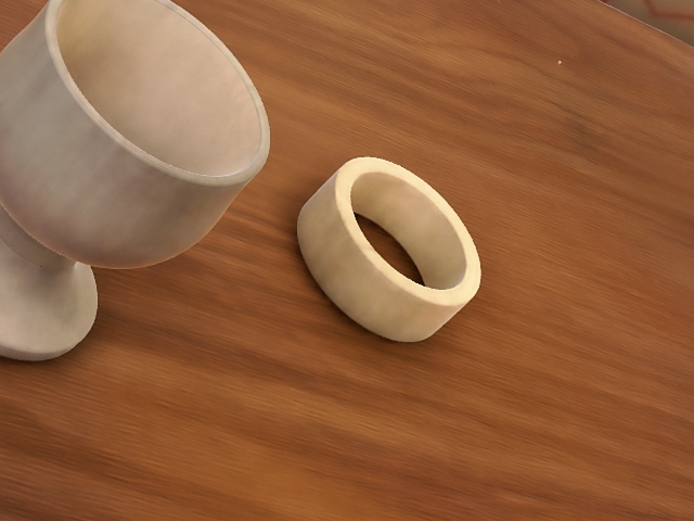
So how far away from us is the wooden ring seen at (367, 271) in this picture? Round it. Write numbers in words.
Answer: eighteen inches
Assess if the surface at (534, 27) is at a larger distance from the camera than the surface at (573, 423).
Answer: yes
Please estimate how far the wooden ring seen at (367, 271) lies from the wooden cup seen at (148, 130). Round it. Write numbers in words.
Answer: three inches
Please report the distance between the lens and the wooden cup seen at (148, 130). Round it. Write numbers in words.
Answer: sixteen inches
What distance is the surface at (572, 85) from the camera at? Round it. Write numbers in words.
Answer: twenty-four inches
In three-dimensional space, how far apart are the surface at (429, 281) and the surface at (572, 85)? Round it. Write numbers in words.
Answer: five inches
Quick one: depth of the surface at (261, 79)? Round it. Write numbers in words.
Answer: twenty inches
